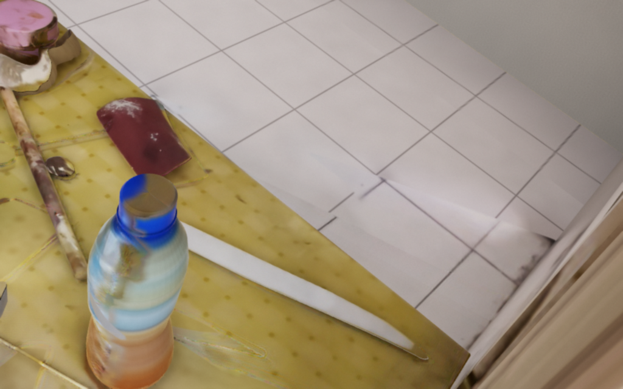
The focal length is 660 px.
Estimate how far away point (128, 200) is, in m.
0.37
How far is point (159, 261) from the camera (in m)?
0.39
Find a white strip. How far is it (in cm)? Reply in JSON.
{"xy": [254, 271], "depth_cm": 59.3}
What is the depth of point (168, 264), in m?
0.40
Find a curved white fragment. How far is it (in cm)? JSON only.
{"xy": [18, 73], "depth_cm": 66.4}
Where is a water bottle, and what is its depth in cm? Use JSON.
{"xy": [139, 358], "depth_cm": 46.3}
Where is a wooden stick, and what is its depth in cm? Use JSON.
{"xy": [29, 147], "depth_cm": 61.8}
